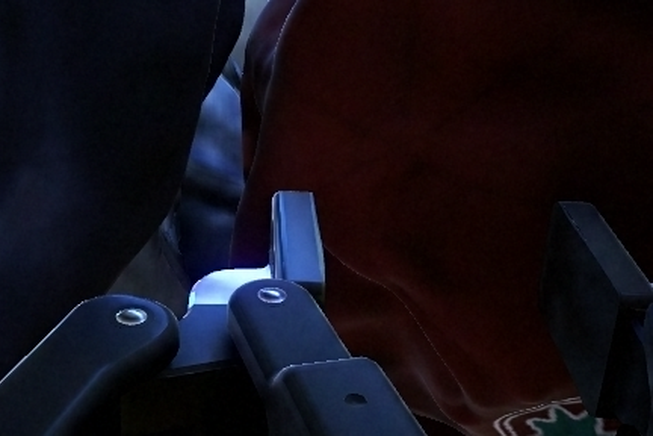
How big a vertical shift, in the end effector's frame, aims the gripper at point x=325, y=173?
Answer: 0.008 m up.
How big a vertical shift, in the end effector's frame, aims the gripper at point x=600, y=426?
Answer: 0.067 m down.
How big a vertical shift, in the end effector's frame, aims the gripper at point x=281, y=61?
Answer: 0.025 m up.
Is point x=600, y=426 left or right of the gripper, and by how much?
Answer: 0.053 m to the right.
How much reach is still needed along the approach axis to get level with point x=281, y=61?
Answer: 0.032 m.
